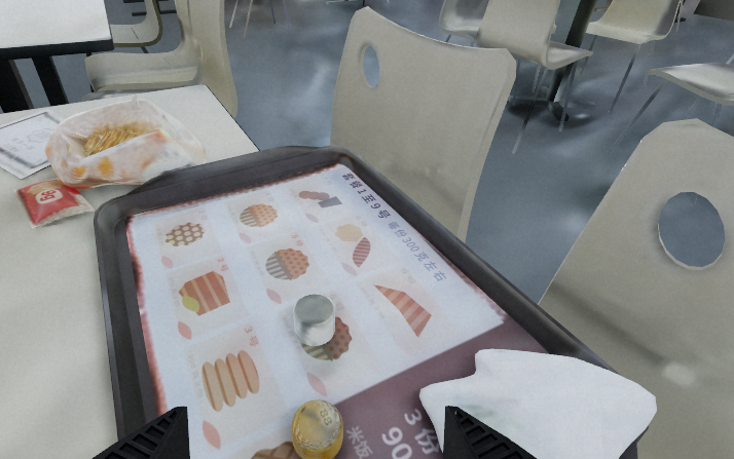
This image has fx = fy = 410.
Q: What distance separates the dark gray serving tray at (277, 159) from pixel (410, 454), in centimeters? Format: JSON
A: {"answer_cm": 33.8}
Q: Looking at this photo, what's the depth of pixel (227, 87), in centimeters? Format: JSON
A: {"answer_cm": 129.7}
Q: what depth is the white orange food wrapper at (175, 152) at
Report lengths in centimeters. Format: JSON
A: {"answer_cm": 43.4}
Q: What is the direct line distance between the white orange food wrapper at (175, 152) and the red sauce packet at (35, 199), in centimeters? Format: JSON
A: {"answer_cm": 15.4}
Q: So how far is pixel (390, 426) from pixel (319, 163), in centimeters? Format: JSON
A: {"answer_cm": 32.6}
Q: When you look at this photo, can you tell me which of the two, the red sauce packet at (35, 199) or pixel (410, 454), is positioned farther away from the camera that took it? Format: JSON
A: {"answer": "red sauce packet at (35, 199)"}
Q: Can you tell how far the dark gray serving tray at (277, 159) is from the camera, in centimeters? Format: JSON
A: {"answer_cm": 47.4}
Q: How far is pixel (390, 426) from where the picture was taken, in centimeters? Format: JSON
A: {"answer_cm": 26.0}
